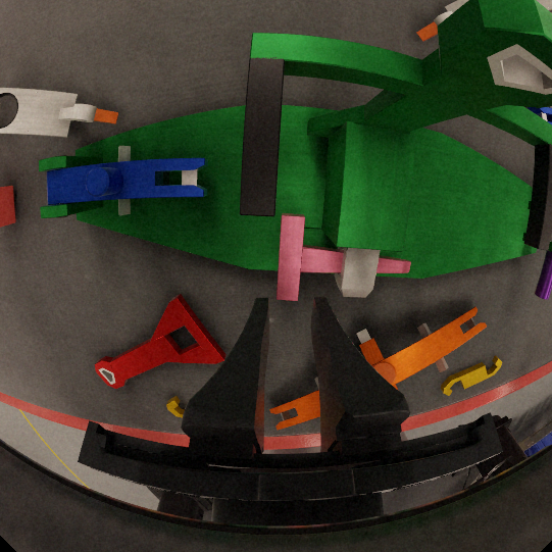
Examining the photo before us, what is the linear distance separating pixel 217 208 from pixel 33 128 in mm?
152

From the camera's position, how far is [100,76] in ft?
0.42

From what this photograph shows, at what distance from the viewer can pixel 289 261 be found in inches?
5.41

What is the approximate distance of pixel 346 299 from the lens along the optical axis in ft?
0.61

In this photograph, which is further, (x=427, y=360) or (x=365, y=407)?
(x=427, y=360)

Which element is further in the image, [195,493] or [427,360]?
[427,360]

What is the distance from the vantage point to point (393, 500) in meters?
0.39

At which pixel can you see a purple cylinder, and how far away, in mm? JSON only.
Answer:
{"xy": [546, 280], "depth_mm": 133}

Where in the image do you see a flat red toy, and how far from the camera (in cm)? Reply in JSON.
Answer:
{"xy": [178, 308], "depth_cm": 17.9}

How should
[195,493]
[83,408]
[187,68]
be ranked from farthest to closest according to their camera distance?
[83,408], [187,68], [195,493]

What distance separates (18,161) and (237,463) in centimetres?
29.0

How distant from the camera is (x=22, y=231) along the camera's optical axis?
0.559 ft

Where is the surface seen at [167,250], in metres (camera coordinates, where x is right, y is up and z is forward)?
(-0.076, 0.018, 0.177)

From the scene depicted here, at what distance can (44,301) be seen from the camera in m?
0.20

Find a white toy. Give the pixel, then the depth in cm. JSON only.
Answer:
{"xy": [49, 119], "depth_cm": 11.4}

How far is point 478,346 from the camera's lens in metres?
0.20

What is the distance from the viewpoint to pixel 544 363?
0.730 feet

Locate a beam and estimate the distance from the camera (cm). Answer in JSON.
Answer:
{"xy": [445, 335], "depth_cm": 16.7}

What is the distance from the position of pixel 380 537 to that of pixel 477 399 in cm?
35.4

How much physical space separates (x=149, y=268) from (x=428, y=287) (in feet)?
0.69

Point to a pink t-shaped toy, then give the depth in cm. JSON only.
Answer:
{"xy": [296, 252], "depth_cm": 13.6}

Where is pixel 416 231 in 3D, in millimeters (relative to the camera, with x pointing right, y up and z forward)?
(93, 29, 157)
